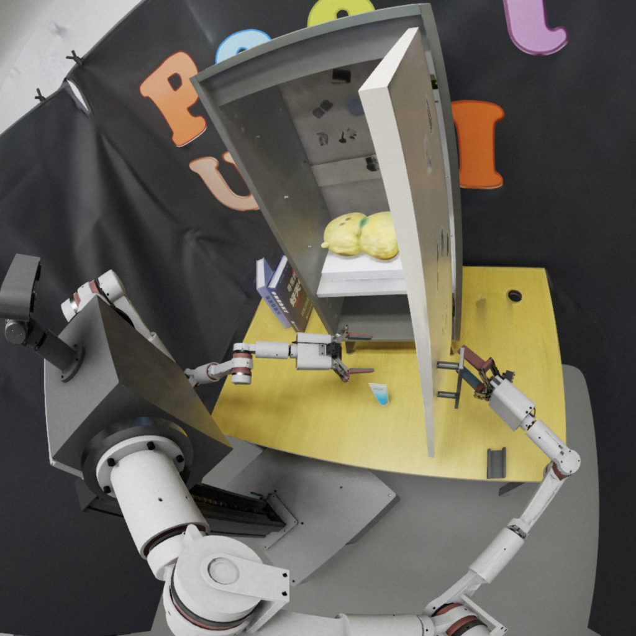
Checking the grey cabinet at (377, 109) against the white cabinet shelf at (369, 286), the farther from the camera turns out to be the white cabinet shelf.
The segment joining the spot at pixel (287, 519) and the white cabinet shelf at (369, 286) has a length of 38 in.
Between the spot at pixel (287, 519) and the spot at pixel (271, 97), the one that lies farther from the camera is the spot at pixel (287, 519).
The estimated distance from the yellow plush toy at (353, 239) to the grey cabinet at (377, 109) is 27 in.
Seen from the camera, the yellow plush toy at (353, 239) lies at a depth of 32 in.
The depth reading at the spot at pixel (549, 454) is 18 in.
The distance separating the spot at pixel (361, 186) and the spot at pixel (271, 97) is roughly 14 in.
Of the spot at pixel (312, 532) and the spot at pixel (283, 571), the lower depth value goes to the spot at pixel (283, 571).
